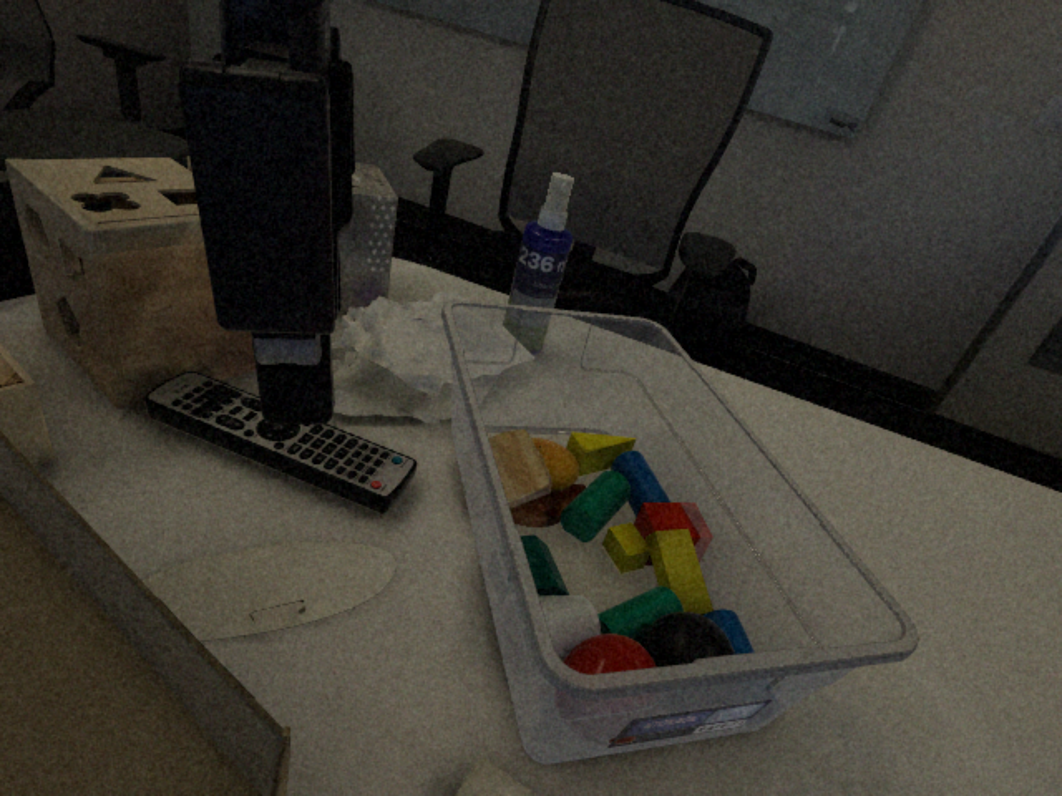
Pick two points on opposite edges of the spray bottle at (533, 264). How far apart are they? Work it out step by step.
Physical span ≈ 4.9 cm
Endpoints: (518, 261), (563, 272)
Span in the image = √((563 − 518)² + (272 − 261)²) = 46 px
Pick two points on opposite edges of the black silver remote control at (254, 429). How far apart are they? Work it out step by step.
Physical span ≈ 20.9 cm
Endpoints: (152, 388), (406, 490)
Span in the image = √((406 − 152)² + (490 − 388)²) = 274 px
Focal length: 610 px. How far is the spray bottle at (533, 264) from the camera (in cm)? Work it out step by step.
Depth = focal length × physical span ÷ span in the image = 610 × 4.9 ÷ 46 = 65.0 cm
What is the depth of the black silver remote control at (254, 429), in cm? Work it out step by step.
Depth = focal length × physical span ÷ span in the image = 610 × 20.9 ÷ 274 = 46.5 cm
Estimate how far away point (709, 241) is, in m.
1.302
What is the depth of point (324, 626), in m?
0.355
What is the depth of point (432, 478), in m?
0.479
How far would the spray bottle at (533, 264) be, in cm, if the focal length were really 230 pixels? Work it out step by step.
Depth = focal length × physical span ÷ span in the image = 230 × 4.9 ÷ 46 = 24.5 cm
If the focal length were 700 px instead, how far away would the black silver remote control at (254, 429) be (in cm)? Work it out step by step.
Depth = focal length × physical span ÷ span in the image = 700 × 20.9 ÷ 274 = 53.4 cm
